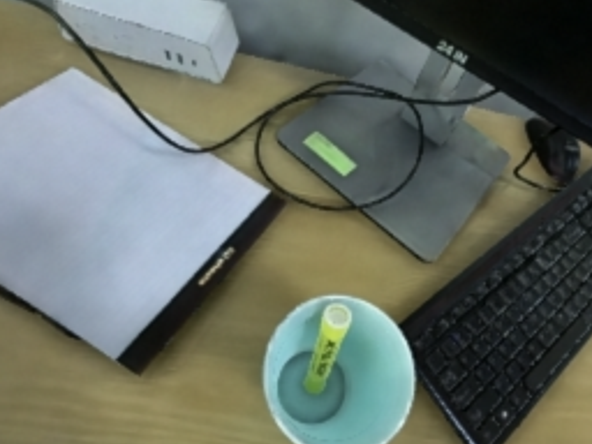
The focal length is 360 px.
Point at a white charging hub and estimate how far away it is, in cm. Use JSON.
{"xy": [206, 49], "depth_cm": 41.4}
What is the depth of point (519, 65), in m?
0.277
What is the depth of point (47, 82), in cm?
40.1
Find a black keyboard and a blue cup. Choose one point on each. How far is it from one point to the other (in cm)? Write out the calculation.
Black keyboard: pixel (565, 294), depth ~ 40.3 cm
Blue cup: pixel (373, 373), depth ~ 28.0 cm
Gap across the image ~ 23.0 cm
Depth gap = 40.3 - 28.0 = 12.3 cm
Total distance = sqrt(gap across the image**2 + depth gap**2) = sqrt(23.0**2 + 12.3**2) = 26.1 cm
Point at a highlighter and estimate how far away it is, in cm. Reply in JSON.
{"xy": [322, 357], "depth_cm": 26.7}
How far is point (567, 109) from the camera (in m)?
0.280
